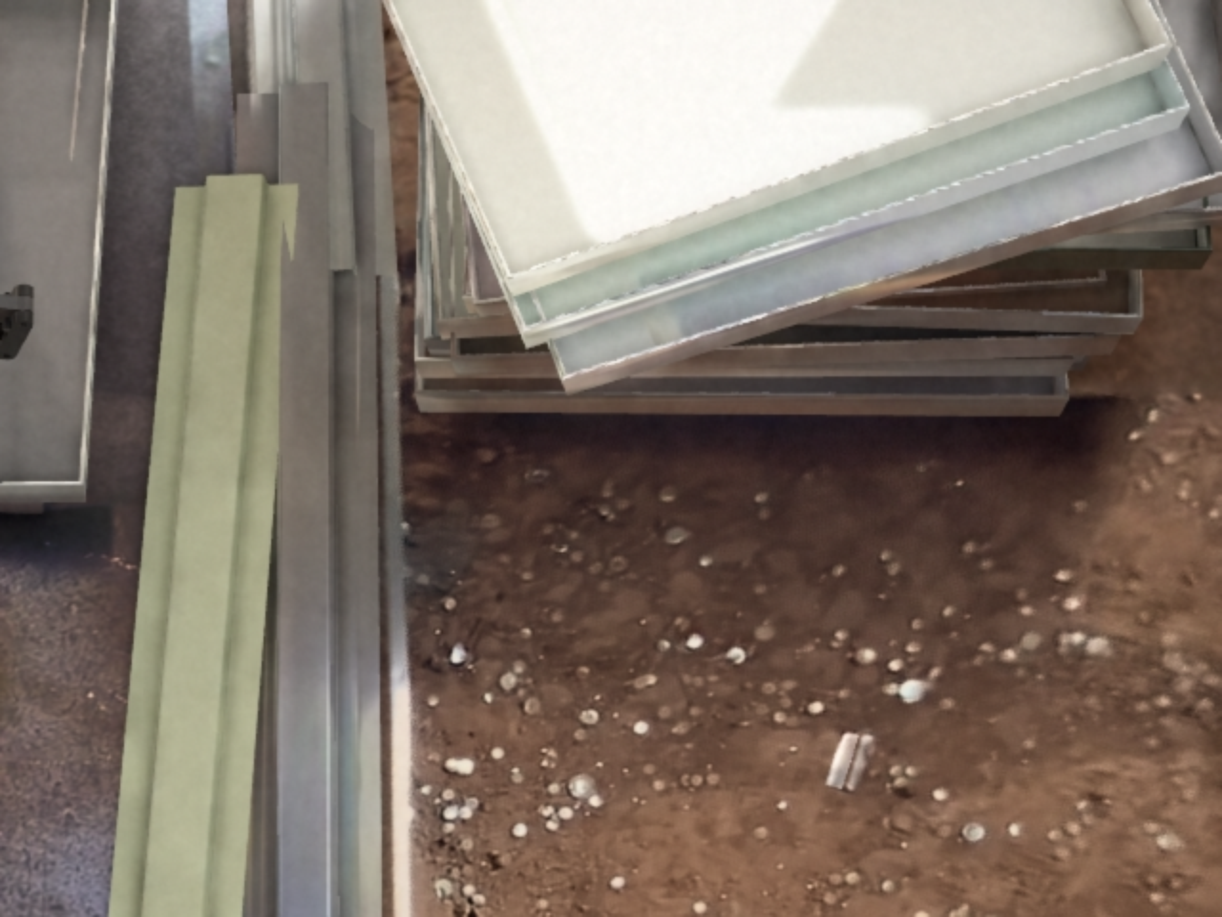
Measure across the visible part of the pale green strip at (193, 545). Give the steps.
Physical size ≈ 8.2 cm
Opposite edges: (143, 541), (270, 553)
Size in the image = √((270 − 143)² + (553 − 541)²) = 128 px
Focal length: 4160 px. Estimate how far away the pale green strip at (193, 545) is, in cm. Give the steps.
Depth = focal length × physical size / size in the image = 4160 × 8.2 / 128 = 266.5 cm
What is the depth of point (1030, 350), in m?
2.517
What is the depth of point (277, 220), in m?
2.699
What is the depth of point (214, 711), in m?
2.547
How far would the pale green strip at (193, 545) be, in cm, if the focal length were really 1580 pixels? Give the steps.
Depth = focal length × physical size / size in the image = 1580 × 8.2 / 128 = 101.2 cm
